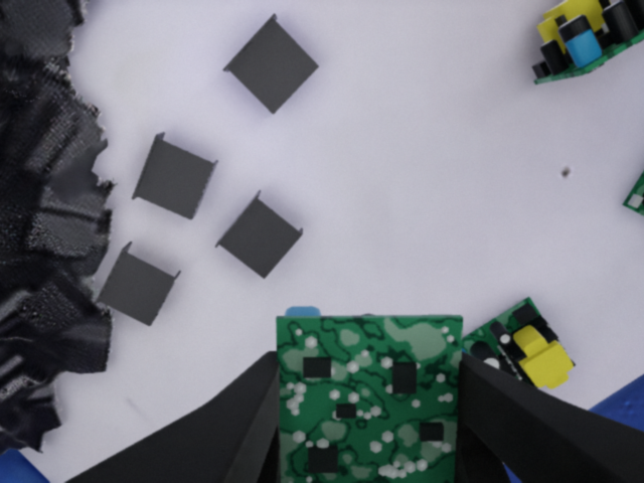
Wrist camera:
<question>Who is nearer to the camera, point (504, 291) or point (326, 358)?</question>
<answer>point (326, 358)</answer>
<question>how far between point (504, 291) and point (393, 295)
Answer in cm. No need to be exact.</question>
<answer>4 centimeters</answer>
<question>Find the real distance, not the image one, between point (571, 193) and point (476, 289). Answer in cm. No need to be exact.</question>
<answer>5 centimeters</answer>
